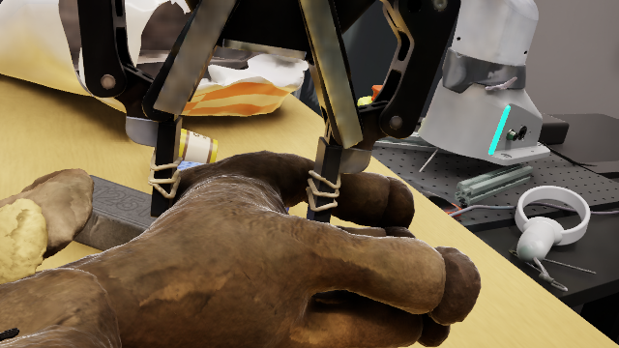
Query: Is it the surface at (x=568, y=162) or the surface at (x=473, y=186) that's farther from the camera? Answer in a sentence.
Result: Seen from the camera, of the surface at (x=568, y=162) and the surface at (x=473, y=186) the further one is the surface at (x=568, y=162).
Query: please estimate depth for the surface at (x=119, y=108)
Answer in a sentence.
Result: Seen from the camera, the surface at (x=119, y=108) lies at a depth of 0.581 meters.
Query: In the actual world, the surface at (x=487, y=94) is how far from the controller at pixel (x=534, y=227)? Answer in a sentence.
Result: The surface at (x=487, y=94) and the controller at pixel (x=534, y=227) sit about 0.222 meters from each other.
Query: Can you measure the surface at (x=600, y=307) to the surface at (x=568, y=162)? Answer in a sentence.
Result: The actual distance between the surface at (x=600, y=307) and the surface at (x=568, y=162) is close to 0.563 meters.
Query: depth of the controller at pixel (x=534, y=227)
Answer in a sentence.
Result: Relative to the camera, the controller at pixel (x=534, y=227) sits at a depth of 0.740 meters.
Query: Quick one: depth of the surface at (x=487, y=94)? Answer in a sentence.
Result: The estimated depth of the surface at (x=487, y=94) from the camera is 0.864 meters.
Query: Camera-to-surface at (x=598, y=217) range? Answer in a sentence.
Result: The z-distance from the camera to the surface at (x=598, y=217) is 0.907 meters.
Query: Does the camera see the surface at (x=345, y=113) from a shorter distance than the surface at (x=600, y=307)? Answer yes or no.
Result: yes
